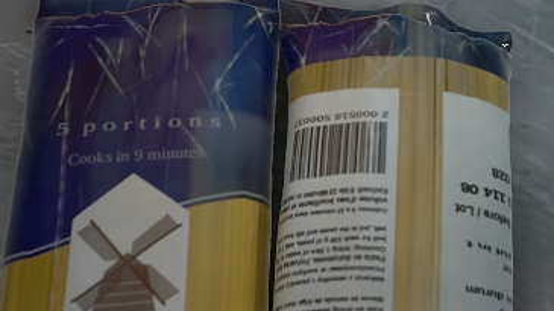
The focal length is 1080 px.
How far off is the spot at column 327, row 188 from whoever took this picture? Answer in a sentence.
It's about 298 millimeters away.

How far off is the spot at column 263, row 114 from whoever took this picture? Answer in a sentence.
It's about 322 millimeters away.

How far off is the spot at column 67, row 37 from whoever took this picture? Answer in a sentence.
It's about 336 millimeters away.

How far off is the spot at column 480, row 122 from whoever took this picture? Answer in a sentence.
It's about 308 millimeters away.

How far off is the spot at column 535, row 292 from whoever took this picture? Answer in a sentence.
It's about 313 millimeters away.

